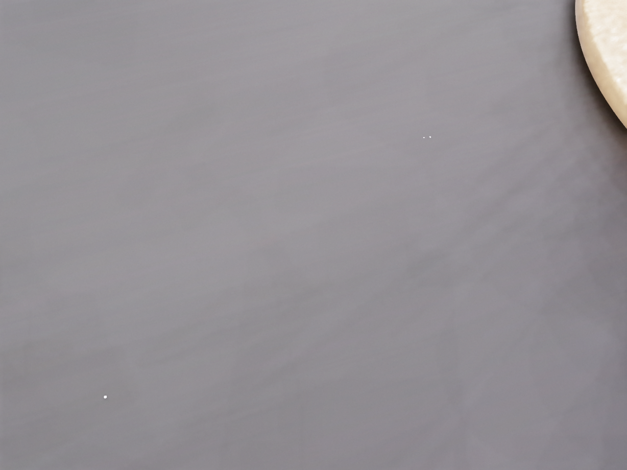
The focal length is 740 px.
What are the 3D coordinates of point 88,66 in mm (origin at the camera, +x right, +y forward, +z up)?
(-71, 235, 53)

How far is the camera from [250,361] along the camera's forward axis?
18.2 cm

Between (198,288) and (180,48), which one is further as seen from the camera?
(180,48)

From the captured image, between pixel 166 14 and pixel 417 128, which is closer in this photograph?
pixel 417 128

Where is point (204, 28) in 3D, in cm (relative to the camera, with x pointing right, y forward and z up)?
(-3.6, 24.5, 6.8)

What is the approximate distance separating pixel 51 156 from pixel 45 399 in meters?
0.074

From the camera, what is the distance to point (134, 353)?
18.3cm

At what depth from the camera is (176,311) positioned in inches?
7.45

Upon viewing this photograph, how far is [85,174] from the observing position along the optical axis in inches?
8.36

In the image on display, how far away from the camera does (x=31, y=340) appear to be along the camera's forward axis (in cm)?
18.5

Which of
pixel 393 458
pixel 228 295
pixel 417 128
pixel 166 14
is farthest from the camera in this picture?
pixel 166 14

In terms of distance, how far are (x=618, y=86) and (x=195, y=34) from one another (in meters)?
0.133

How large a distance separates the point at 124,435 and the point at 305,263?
0.204 feet

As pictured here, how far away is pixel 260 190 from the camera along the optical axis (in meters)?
0.210

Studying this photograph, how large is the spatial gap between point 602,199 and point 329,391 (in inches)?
3.80

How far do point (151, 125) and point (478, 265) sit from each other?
104 mm

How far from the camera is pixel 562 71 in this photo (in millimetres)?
236

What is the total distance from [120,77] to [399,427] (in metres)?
0.137

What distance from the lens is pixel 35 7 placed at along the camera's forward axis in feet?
0.819

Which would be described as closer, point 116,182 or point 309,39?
point 116,182

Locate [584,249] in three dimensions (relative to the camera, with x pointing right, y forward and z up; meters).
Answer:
(0.073, 0.201, -0.004)

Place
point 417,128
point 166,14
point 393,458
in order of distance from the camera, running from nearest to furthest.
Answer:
1. point 393,458
2. point 417,128
3. point 166,14

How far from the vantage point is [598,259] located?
19.9cm
